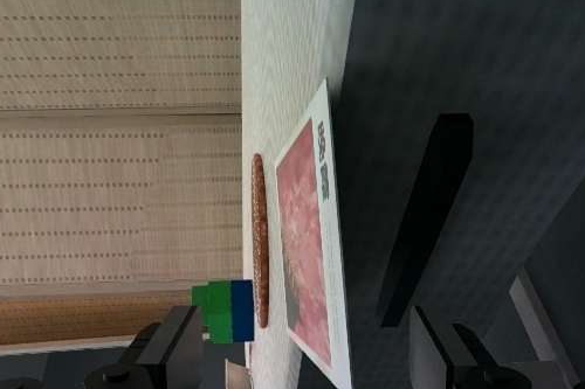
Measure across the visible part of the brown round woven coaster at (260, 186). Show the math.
Actual size ≈ 14.9 cm
Edges: (256, 153), (263, 328)
Apparent size = √((263 − 256)² + (328 − 153)²) = 175 px
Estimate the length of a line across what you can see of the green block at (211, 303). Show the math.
Actual size ≈ 8.1 cm
Edges: (211, 281), (211, 339)
Apparent size = 339 − 281 = 58 px
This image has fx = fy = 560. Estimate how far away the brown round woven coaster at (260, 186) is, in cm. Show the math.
Depth = focal length × actual size ÷ apparent size = 560 × 14.9 ÷ 175 = 47.7 cm
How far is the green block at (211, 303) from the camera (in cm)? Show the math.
Depth = focal length × actual size ÷ apparent size = 560 × 8.1 ÷ 58 = 78.2 cm
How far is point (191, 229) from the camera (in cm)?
158.9
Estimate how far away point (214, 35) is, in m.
1.21
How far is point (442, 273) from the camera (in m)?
0.26
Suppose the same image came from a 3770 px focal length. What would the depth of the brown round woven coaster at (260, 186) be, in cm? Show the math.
Depth = focal length × actual size ÷ apparent size = 3770 × 14.9 ÷ 175 = 321.0 cm
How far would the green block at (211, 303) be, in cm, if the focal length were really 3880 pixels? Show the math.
Depth = focal length × actual size ÷ apparent size = 3880 × 8.1 ÷ 58 = 541.9 cm
